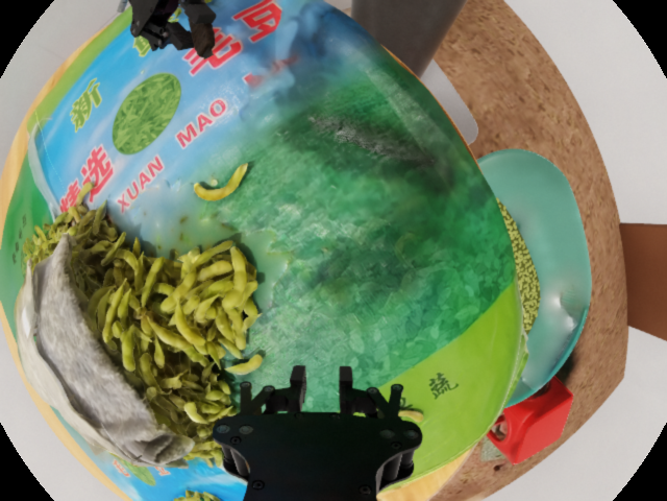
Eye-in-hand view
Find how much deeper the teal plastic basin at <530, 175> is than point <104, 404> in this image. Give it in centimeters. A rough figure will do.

22 centimeters

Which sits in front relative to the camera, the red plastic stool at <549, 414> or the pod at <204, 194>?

The pod

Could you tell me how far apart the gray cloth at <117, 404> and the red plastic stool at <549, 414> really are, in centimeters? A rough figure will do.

114 centimeters

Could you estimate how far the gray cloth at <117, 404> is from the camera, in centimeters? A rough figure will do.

14 centimeters

